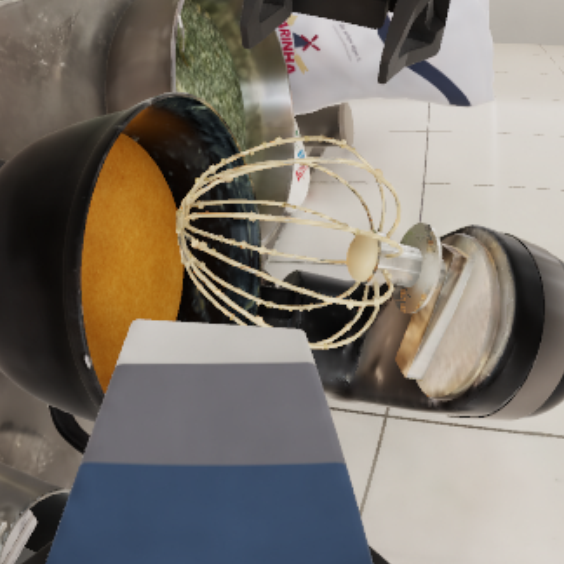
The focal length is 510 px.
The straight-line distance between point x=378, y=154 and the wire whisk located at x=416, y=281 is 1.049 meters.
From the viewpoint of this photo, the wire whisk located at x=416, y=281 is 0.304 meters away.
The photo places point x=138, y=523 at a depth of 0.084 meters.
Of point x=0, y=519 and point x=563, y=512, the more distant from the viewpoint is point x=563, y=512.
Between point x=430, y=44 and point x=119, y=335, the one closer to the camera is point x=430, y=44.
